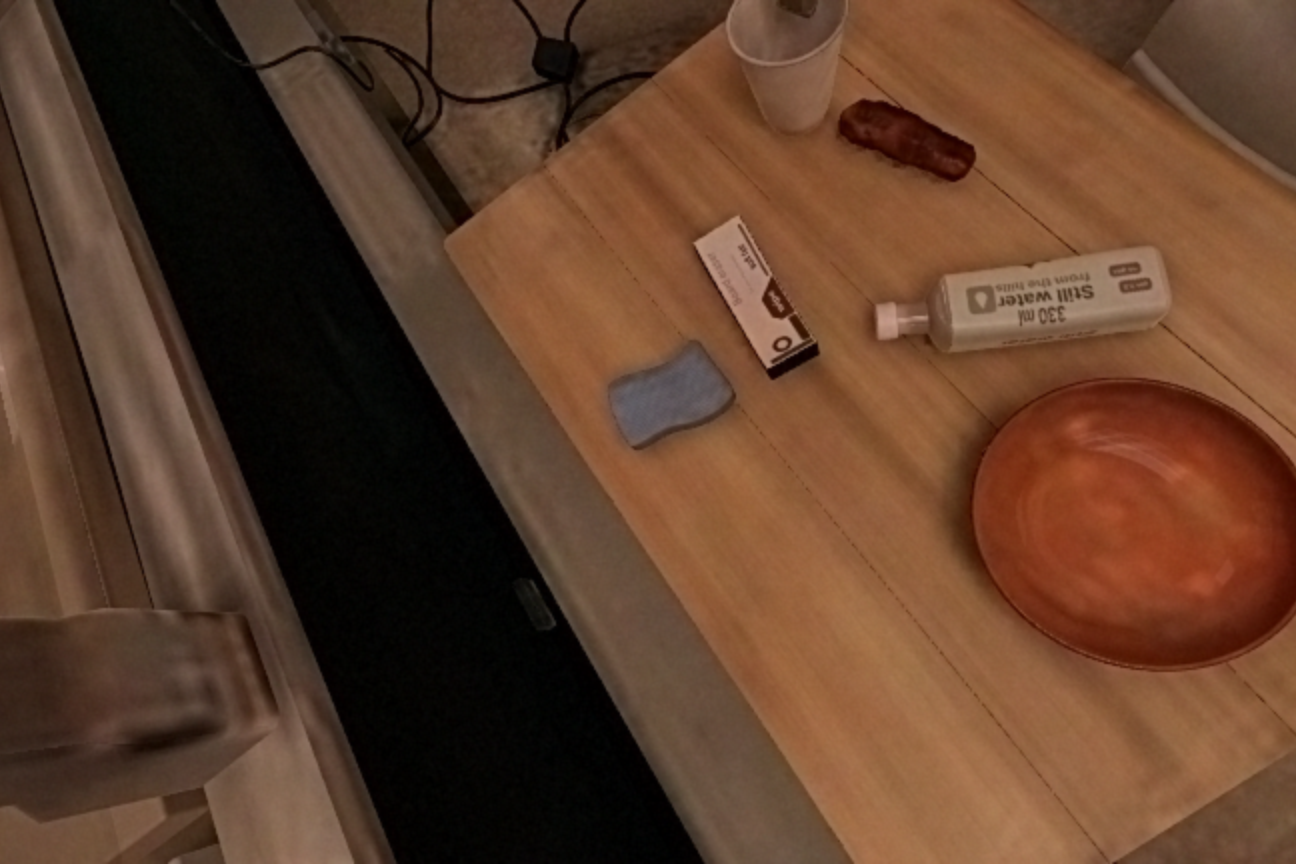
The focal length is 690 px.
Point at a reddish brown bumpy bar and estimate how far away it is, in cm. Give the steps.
Pixel: (911, 135)
Opposite edges: (842, 112), (973, 163)
Size in pixels = √((973 − 842)² + (163 − 112)²) = 141 px
Real size ≈ 13.3 cm
Depth = focal length × real size / size in pixels = 690 × 13.3 / 141 = 65.1 cm
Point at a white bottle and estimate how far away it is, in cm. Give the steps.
Pixel: (951, 317)
Opposite edges: (1028, 264), (1038, 341)
Size in pixels = √((1038 − 1028)² + (341 − 264)²) = 78 px
Real size ≈ 6.3 cm
Depth = focal length × real size / size in pixels = 690 × 6.3 / 78 = 55.7 cm
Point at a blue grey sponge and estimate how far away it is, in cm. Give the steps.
Pixel: (659, 405)
Opposite edges: (617, 423), (719, 371)
Size in pixels = √((719 − 617)² + (423 − 371)²) = 114 px
Real size ≈ 10.7 cm
Depth = focal length × real size / size in pixels = 690 × 10.7 / 114 = 64.8 cm
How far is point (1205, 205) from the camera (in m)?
0.570
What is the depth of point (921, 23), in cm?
69.3
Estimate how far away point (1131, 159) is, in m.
0.597
